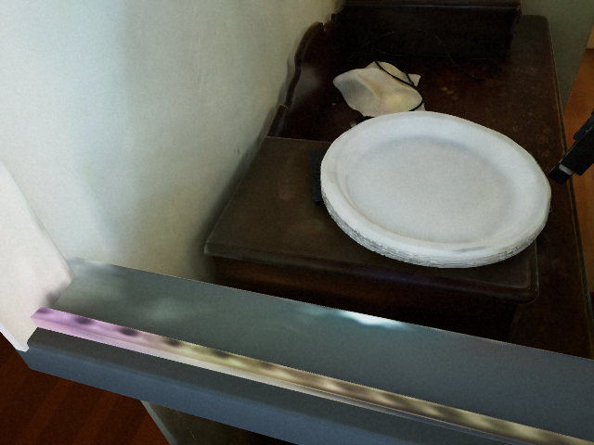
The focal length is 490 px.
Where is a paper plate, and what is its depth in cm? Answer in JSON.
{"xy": [475, 180], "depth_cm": 60.0}
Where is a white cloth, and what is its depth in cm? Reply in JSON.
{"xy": [367, 93], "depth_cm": 94.4}
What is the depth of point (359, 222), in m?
0.519
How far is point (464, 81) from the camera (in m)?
1.043
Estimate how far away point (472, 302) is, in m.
0.542
